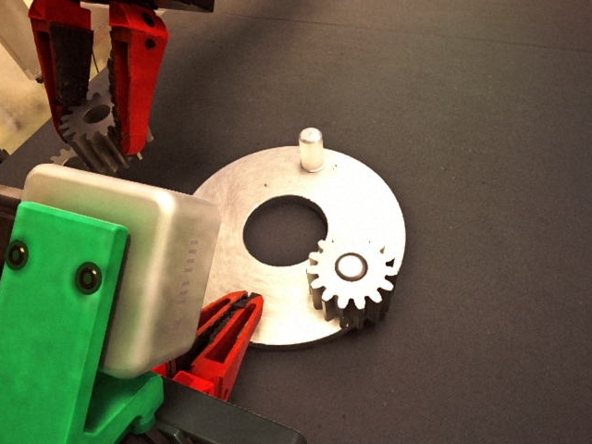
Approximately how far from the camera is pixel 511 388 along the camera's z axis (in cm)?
17.7

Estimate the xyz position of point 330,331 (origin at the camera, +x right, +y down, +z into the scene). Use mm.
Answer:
(17, 54, 193)

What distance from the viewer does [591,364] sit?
0.587ft

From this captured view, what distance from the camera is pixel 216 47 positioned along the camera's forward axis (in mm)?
369

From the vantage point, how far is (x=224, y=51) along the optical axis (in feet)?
1.193

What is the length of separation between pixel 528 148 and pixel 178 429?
259 millimetres

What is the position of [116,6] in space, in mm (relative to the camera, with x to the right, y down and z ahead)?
(-82, -99, 179)

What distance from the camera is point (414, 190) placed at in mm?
247

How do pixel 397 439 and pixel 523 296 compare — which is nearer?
pixel 397 439

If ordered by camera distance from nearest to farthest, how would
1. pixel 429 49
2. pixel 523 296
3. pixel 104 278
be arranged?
pixel 104 278
pixel 523 296
pixel 429 49

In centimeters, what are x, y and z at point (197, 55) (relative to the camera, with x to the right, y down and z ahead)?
(-9.2, -15.6, 36.5)

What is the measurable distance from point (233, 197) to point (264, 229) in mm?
30

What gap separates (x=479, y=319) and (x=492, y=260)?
0.119ft

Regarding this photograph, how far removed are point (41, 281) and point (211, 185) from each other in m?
0.181

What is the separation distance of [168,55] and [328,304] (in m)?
0.304

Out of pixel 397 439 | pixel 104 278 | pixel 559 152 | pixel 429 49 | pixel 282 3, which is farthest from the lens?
pixel 282 3

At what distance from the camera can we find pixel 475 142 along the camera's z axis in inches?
10.39

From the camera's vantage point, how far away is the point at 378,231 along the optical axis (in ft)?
0.731

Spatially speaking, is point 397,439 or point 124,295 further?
point 397,439

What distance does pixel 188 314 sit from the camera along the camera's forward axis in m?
0.095

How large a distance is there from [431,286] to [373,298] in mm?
52

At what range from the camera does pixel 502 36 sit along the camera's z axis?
328mm
